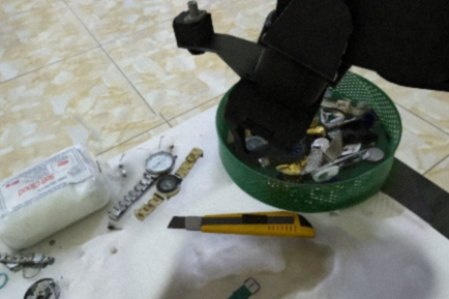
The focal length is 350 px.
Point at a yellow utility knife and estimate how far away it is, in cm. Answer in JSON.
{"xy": [290, 221], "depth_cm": 38.7}
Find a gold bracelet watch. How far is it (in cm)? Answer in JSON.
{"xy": [168, 189], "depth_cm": 44.0}
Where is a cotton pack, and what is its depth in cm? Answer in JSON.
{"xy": [53, 192], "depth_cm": 41.0}
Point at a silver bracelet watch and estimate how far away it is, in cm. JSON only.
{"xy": [159, 159], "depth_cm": 46.3}
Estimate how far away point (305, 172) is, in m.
0.434
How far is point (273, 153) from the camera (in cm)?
31.5
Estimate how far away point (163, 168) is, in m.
0.453
